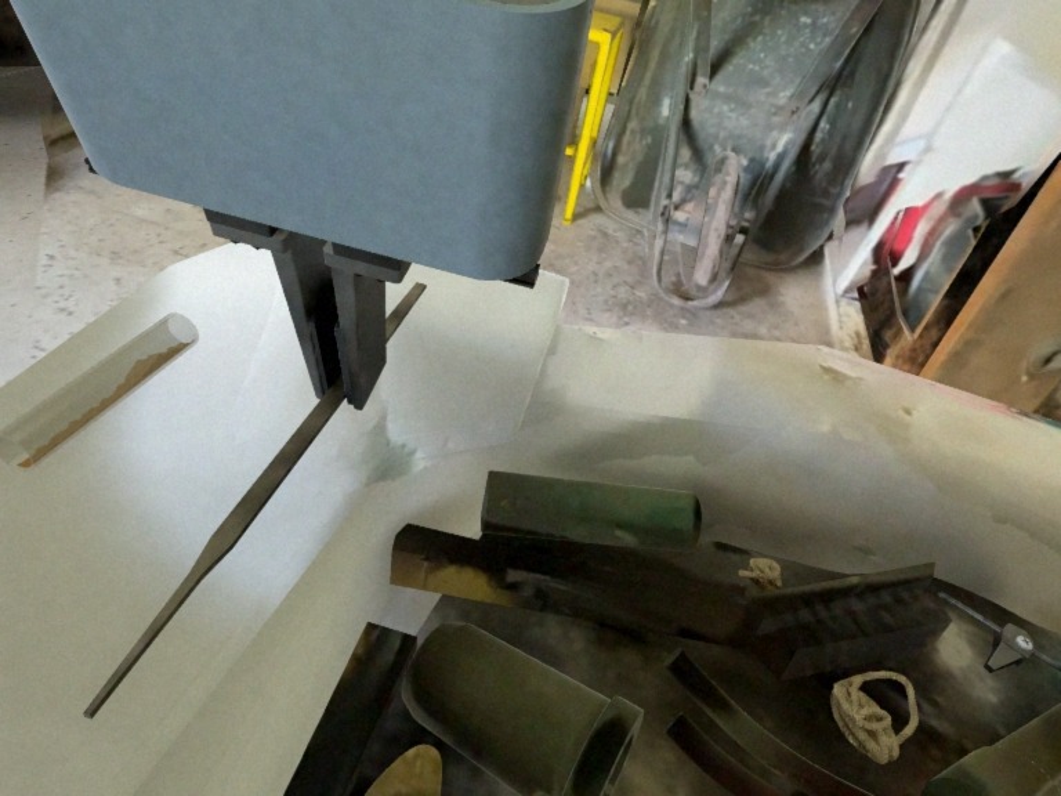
Tell me which of the thin metal blade and the green pipe fitting at x=499, y=681 is more distant from the lens.
Probably the green pipe fitting.
the dark green cylinder at x=543, y=498 broader than 6 cm
(Y/N)
N
distance the thin metal blade at x=212, y=550 and the dark bar at x=358, y=701
Give it in centimetres.
Approximately 11.5 cm.
What's the overall length of the dark green cylinder at x=543, y=498, in centimetres?
That's around 12.6 cm.
Say the depth of the dark bar at x=358, y=701. Give it in centimetres.
It's about 29.7 cm away.
If I'm looking through this camera, how far away is the clear plastic tube at x=58, y=426, in centimetres?
Estimated at 27.5 cm.
